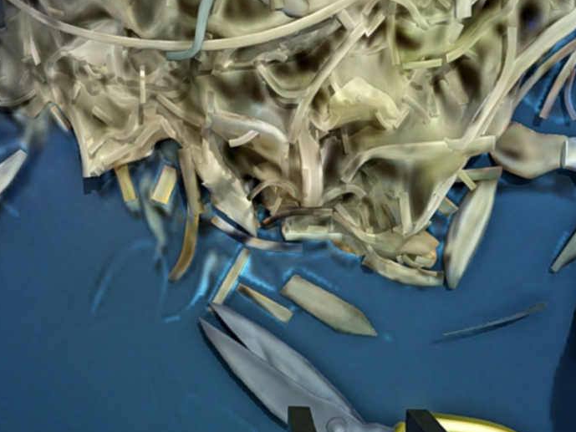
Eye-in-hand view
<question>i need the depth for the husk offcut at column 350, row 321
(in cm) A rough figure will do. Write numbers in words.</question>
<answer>Twenty-eight centimetres.</answer>
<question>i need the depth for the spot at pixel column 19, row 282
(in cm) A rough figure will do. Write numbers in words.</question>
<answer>Twenty-eight centimetres.</answer>
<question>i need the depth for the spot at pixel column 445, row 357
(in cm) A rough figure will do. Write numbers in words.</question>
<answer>Twenty-eight centimetres.</answer>
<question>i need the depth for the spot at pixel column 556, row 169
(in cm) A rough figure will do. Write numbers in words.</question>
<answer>Twenty-nine centimetres.</answer>
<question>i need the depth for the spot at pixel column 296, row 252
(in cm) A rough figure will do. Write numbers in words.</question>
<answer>Twenty-eight centimetres.</answer>
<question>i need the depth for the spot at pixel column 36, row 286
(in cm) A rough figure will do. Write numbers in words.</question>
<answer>Twenty-eight centimetres.</answer>
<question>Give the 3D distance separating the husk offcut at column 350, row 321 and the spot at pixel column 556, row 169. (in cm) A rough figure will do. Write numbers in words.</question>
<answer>Thirteen centimetres.</answer>
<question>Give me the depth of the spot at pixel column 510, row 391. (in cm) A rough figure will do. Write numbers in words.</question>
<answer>Twenty-eight centimetres.</answer>
